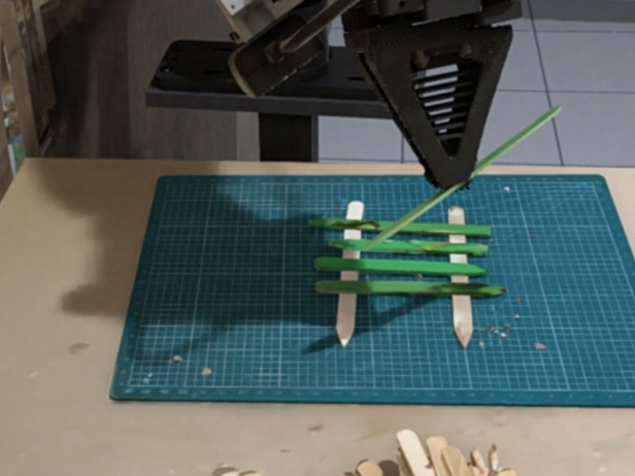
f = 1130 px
Looking at this photo, what's the depth of the green cutting mat at pixel (589, 309) (m)? Format: JSON
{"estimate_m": 0.643}

For this image, determine the depth of the surface at (509, 201). [m] Format: JSON
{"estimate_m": 0.734}

Along the viewing direction, how far away is the light green stick at pixel (397, 226) (m)? Format: JSON
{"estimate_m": 0.559}

Is the surface at (404, 107) more remote from the camera than the surface at (450, 274)? Format: JSON
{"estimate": false}

So how far away from us is the surface at (472, 346) in this picture (m)? Format: JSON
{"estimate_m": 0.617}

